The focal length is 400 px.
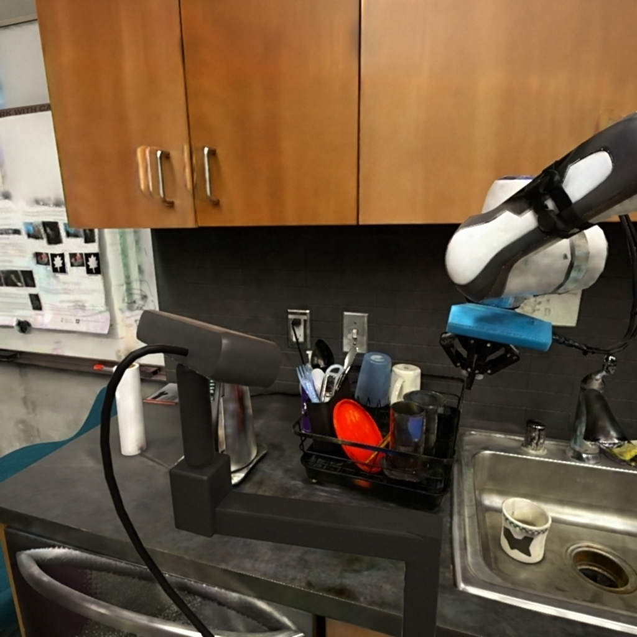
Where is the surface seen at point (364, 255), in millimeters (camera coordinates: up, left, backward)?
(165, -121, -1057)

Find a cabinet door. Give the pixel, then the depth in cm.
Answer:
[128,60], 81.1 cm

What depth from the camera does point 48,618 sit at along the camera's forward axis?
0.77 m

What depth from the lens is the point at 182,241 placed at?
3.952 feet

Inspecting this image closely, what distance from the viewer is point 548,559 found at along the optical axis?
30.87 inches

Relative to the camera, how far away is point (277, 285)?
1148mm

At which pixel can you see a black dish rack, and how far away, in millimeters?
[335,441], 737 millimeters

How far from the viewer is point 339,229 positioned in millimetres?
1061

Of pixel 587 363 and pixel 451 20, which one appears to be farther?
pixel 587 363

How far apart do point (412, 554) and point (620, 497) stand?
824mm

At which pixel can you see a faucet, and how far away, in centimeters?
(590,435), 64.5 centimeters

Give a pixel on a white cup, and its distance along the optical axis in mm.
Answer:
(530, 534), 751 mm

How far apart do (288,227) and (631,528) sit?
3.398ft

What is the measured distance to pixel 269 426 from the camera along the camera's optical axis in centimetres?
104.4

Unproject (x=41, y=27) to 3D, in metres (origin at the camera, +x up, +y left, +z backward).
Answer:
(0.612, 0.582, -0.851)

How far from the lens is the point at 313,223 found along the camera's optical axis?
2.547 feet

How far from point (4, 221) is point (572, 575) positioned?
2.08 meters

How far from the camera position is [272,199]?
79.0 centimetres

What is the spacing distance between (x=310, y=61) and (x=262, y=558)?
0.83 meters

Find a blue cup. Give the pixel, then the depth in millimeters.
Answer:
(373, 368), 1006 millimeters

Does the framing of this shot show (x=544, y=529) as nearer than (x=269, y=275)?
Yes

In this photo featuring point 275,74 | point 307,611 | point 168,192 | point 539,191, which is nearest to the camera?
point 539,191
